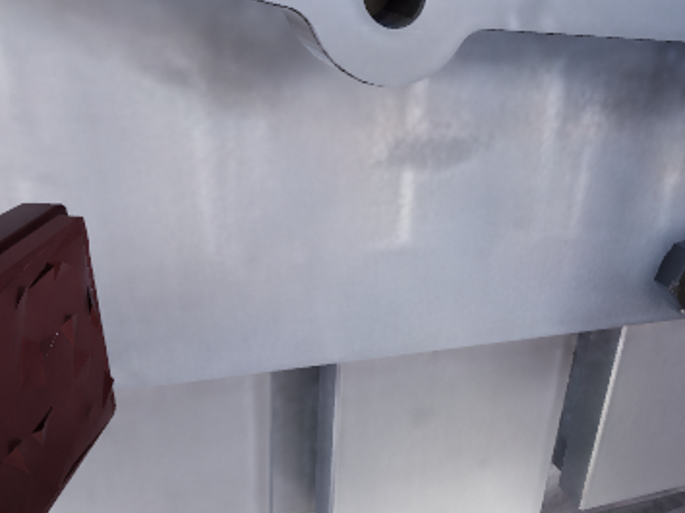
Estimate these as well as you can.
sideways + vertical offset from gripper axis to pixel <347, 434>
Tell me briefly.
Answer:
Go 2.1 centimetres to the left and 9.0 centimetres down.
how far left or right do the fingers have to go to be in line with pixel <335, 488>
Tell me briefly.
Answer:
It's 2.6 centimetres to the left.
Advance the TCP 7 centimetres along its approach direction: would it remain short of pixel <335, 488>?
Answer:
yes
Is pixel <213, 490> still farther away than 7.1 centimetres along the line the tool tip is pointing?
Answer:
yes
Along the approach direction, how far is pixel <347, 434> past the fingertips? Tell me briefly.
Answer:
Pixel <347, 434> is 12.2 centimetres ahead.
